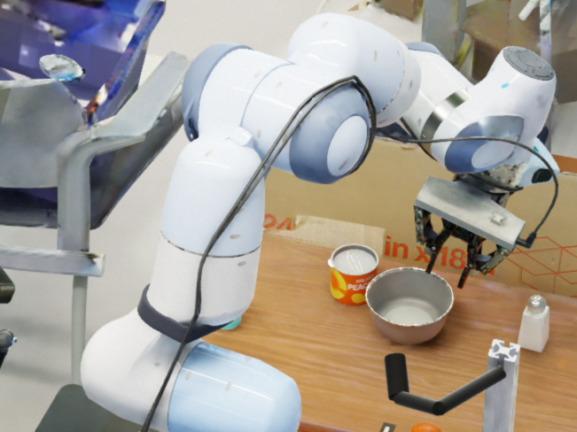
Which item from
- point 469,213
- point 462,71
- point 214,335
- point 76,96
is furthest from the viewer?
point 462,71

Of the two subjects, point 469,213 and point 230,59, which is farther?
point 469,213

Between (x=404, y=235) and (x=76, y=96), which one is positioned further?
(x=76, y=96)

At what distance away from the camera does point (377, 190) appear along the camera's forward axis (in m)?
3.75

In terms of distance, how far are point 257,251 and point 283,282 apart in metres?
0.82

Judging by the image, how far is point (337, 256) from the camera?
12.085ft

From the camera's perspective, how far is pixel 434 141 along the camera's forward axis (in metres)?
3.17

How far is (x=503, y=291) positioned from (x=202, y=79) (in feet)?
3.02

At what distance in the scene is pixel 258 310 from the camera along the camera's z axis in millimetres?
3672

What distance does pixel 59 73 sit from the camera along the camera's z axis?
13.858 ft

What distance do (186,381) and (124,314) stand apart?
186.5 centimetres

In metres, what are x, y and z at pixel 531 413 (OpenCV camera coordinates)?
(0.316, 0.258, 3.524)

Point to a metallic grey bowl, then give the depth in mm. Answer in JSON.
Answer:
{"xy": [415, 319], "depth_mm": 3658}

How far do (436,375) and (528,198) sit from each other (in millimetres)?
289

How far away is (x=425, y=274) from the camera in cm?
366.5

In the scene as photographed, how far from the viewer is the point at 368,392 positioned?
11.648 ft

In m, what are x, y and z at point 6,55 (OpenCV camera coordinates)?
(-0.471, -0.269, 4.524)

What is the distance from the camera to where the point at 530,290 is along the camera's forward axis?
3710 millimetres
